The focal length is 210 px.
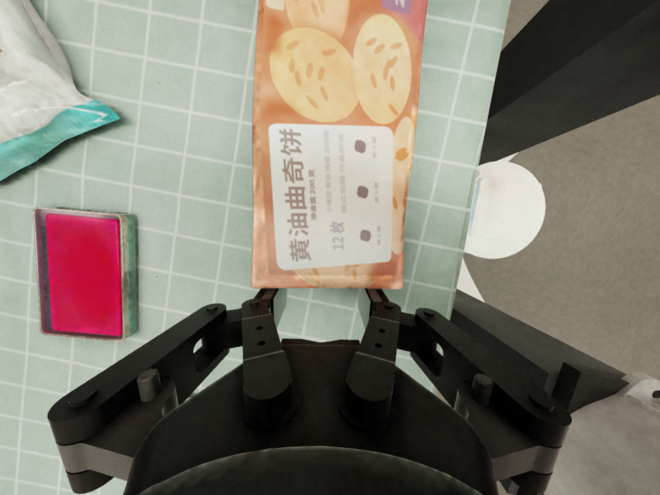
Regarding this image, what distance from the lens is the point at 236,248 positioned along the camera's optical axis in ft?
0.68

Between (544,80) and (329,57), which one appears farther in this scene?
(544,80)

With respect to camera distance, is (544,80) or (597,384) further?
(544,80)

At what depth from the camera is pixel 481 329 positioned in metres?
0.31

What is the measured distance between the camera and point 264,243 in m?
0.12

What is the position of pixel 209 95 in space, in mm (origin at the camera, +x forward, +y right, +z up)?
(195, -110, 138)

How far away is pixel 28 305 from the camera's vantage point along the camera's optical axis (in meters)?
0.22

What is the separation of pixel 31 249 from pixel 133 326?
0.13m

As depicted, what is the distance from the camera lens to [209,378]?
0.727 feet

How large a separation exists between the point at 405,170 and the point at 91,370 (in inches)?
14.00

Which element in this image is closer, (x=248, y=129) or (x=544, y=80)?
(x=248, y=129)

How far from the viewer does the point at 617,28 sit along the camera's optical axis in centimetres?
22.3

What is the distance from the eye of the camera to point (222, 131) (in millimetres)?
198

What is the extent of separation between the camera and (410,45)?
0.12m

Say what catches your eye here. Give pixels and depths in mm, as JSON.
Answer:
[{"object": "flat red rectangular box", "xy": [94, 291], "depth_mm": 202}]

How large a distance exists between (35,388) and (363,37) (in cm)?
43.8

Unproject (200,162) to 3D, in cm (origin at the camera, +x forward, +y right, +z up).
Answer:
(20.1, -12.2, 8.0)

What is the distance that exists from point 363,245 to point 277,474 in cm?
11.4
